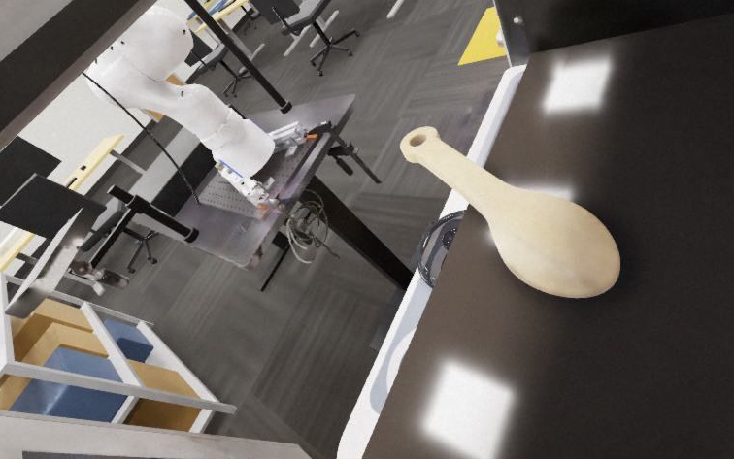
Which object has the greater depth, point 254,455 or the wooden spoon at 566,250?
Point 254,455 sits farther back.
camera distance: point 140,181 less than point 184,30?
no
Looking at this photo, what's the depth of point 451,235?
Depth: 15.8 inches.
